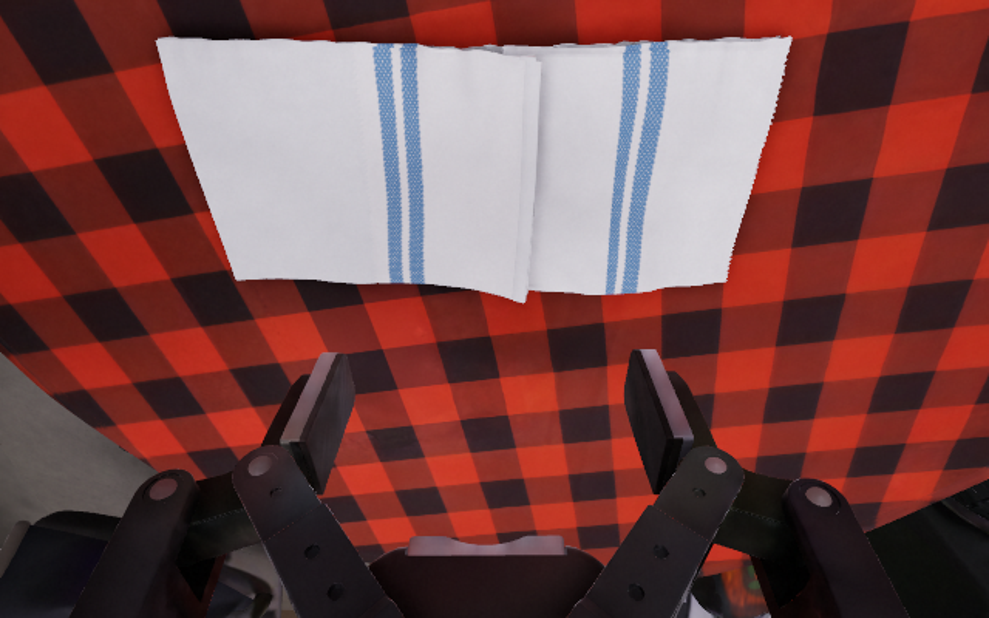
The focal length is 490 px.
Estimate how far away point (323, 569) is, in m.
0.09
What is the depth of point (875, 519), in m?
0.47
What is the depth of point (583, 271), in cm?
29.3
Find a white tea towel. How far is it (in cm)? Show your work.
Pixel: (411, 195)
Edges: (196, 170), (755, 168)
Span in pixels = sqrt((755 - 196)**2 + (170 - 168)**2) = 559 px
True span ~ 31.2 cm
Distance = focal length * true span / span in pixels = 490 * 31.2 / 559 = 27.3 cm
